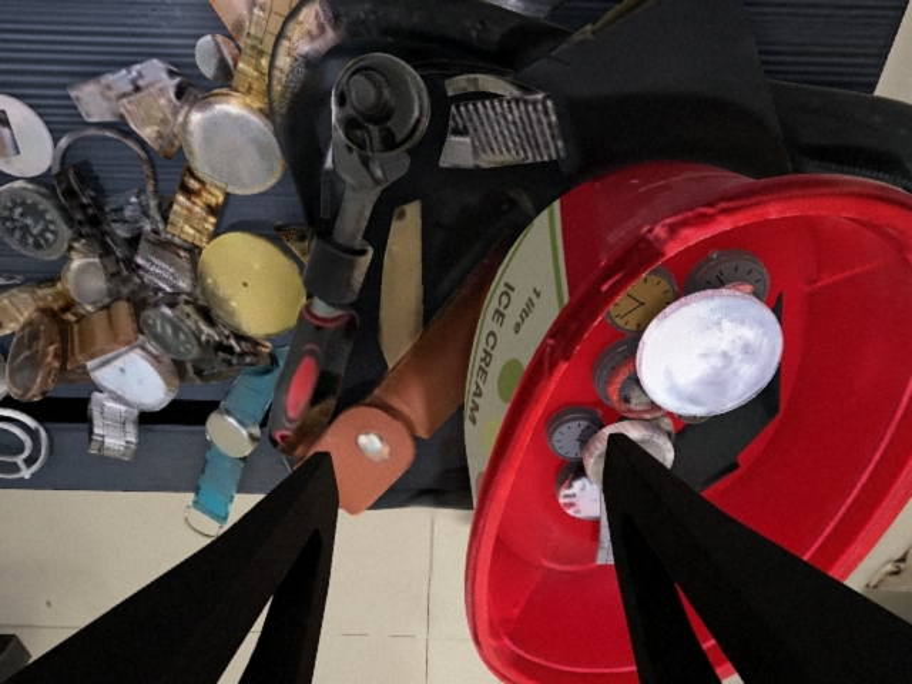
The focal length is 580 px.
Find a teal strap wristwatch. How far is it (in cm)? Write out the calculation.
Pixel: (237, 418)
Edges: (205, 429), (256, 445)
Apparent size = sqrt((256 - 205)**2 + (445 - 429)**2) = 53 px
True size ~ 2.4 cm
Depth = focal length * true size / apparent size = 580 * 2.4 / 53 = 26.3 cm
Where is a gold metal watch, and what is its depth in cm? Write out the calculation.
Pixel: (213, 130)
Edges: (185, 114), (272, 127)
Apparent size = sqrt((272 - 185)**2 + (127 - 114)**2) = 88 px
True size ~ 2.6 cm
Depth = focal length * true size / apparent size = 580 * 2.6 / 88 = 17.1 cm
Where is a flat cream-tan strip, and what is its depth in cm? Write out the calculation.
Pixel: (405, 250)
Edges: (381, 284), (421, 284)
Apparent size = 421 - 381 = 40 px
True size ~ 1.4 cm
Depth = focal length * true size / apparent size = 580 * 1.4 / 40 = 20.3 cm
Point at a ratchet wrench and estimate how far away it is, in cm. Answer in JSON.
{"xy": [372, 150], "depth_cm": 16.2}
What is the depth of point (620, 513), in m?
0.104
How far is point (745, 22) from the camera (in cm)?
16.1
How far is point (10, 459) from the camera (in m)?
0.265
